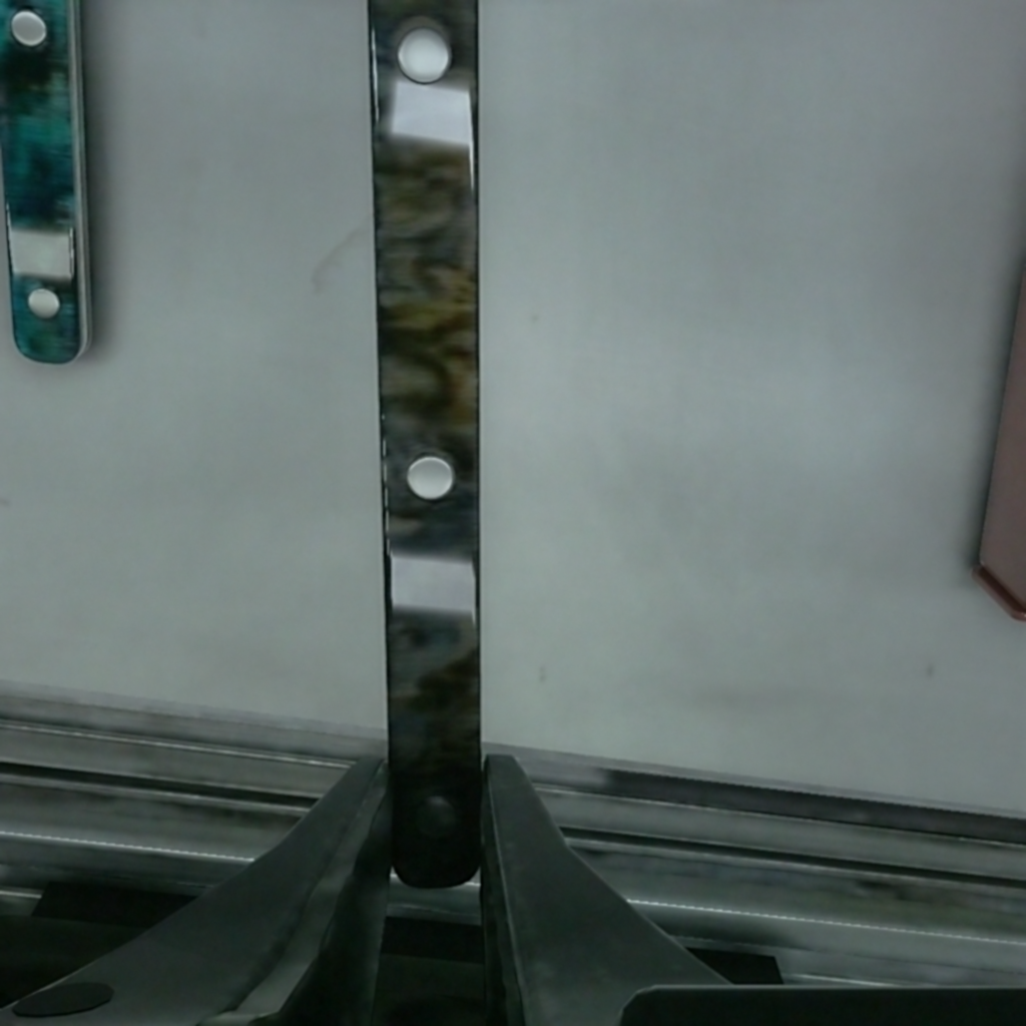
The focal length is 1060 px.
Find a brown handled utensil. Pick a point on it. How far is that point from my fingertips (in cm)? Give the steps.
Where the fingertips would meet: pixel (435, 742), depth ≈ 14.0 cm
Brown handled utensil: pixel (417, 599), depth ≈ 13.1 cm
Ahead = object depth - fingertip depth = 13.1 - 14.0 = -0.9 cm
Right of the fingertips ≈ -0.2 cm
Down from the fingertips ≈ -2.0 cm
Distance = √(ahead² + right² + down²) = √((-0.9)² + (-0.2)² + (-2.0)²) = 2.2 cm
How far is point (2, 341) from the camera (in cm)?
20.5
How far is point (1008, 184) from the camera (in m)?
0.199
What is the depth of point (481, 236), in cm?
20.0
